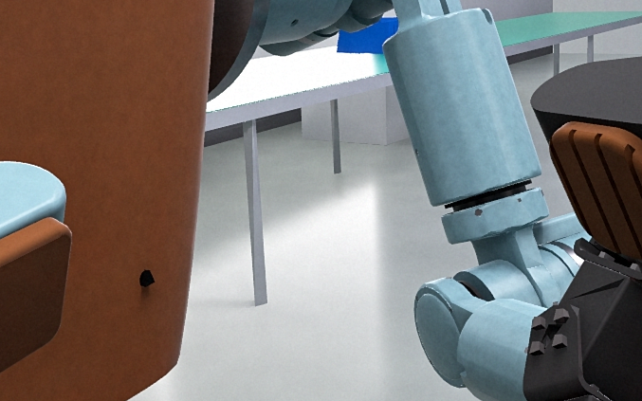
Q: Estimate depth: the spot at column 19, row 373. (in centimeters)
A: I'd estimate 35.2 cm.
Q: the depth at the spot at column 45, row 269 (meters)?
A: It's about 0.114 m away.
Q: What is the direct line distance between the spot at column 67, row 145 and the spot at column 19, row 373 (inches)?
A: About 3.5 in, straight-line.
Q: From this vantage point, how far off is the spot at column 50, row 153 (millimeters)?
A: It's roughly 351 mm from the lens.
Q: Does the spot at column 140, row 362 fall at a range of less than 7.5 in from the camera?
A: no
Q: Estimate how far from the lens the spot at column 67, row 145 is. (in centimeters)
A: Looks like 35.8 cm.
